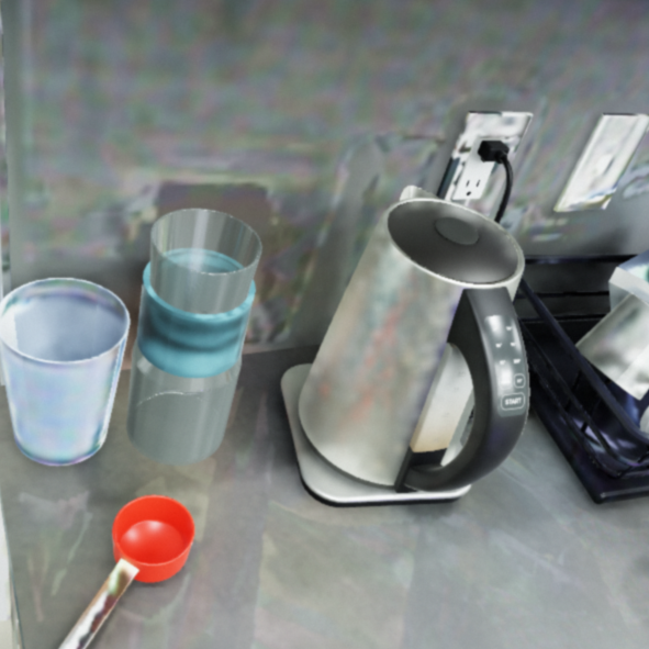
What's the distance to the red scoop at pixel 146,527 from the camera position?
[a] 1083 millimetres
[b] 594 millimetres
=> [b] 594 millimetres
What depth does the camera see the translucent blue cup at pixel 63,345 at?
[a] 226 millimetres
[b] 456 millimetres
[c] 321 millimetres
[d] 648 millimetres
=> [d] 648 millimetres
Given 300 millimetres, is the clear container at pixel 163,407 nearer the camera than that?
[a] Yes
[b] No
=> [b] No
